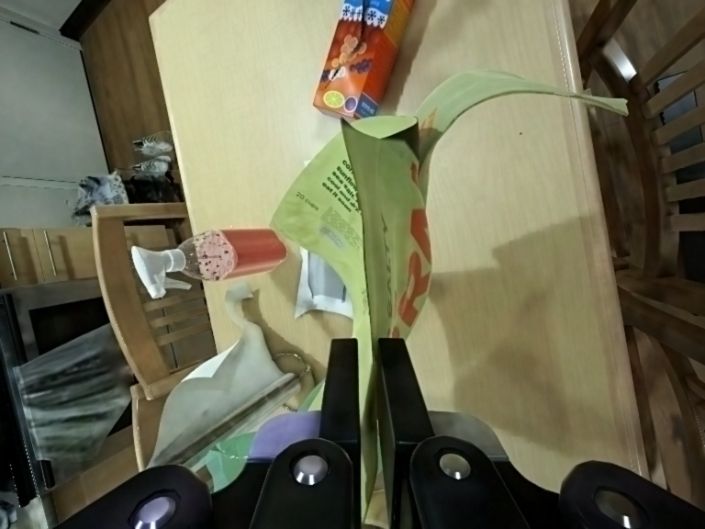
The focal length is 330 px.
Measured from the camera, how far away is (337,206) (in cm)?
28.6

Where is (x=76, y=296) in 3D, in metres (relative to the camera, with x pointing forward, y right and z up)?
(1.371, -1.153, -0.132)

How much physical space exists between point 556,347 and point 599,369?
0.169 ft

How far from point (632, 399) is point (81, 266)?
6.316 feet

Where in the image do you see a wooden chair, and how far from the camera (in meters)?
(118, 303), 0.761 meters

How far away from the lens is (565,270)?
1.368ft

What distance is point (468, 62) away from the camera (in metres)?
0.442

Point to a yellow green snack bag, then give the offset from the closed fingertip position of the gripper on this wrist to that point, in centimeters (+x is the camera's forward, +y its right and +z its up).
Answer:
(350, 224), offset (20.3, -0.6, 6.5)

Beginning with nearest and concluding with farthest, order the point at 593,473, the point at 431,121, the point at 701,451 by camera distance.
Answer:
the point at 593,473
the point at 431,121
the point at 701,451

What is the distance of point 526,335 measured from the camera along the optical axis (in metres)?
0.447

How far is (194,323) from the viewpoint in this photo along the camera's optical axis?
1.794m

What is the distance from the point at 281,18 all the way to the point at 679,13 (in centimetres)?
107.2

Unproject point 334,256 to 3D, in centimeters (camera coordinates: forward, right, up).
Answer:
(36.7, -2.0, 0.9)

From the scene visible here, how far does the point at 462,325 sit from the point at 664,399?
0.973 m

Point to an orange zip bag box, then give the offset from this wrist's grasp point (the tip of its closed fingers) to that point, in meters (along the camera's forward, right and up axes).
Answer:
(351,91), offset (0.374, -0.006, 0.275)

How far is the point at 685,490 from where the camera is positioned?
98.7cm

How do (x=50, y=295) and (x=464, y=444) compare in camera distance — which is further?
(x=50, y=295)

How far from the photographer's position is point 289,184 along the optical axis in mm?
605

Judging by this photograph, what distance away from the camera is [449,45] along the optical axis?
450mm

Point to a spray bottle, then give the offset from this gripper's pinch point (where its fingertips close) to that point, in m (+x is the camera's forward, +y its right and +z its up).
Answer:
[218, 262], offset (0.403, -0.207, 0.032)

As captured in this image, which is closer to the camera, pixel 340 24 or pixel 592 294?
pixel 592 294

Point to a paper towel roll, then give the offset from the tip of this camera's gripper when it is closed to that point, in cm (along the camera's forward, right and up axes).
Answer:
(210, 394), offset (42.1, -22.6, -17.4)
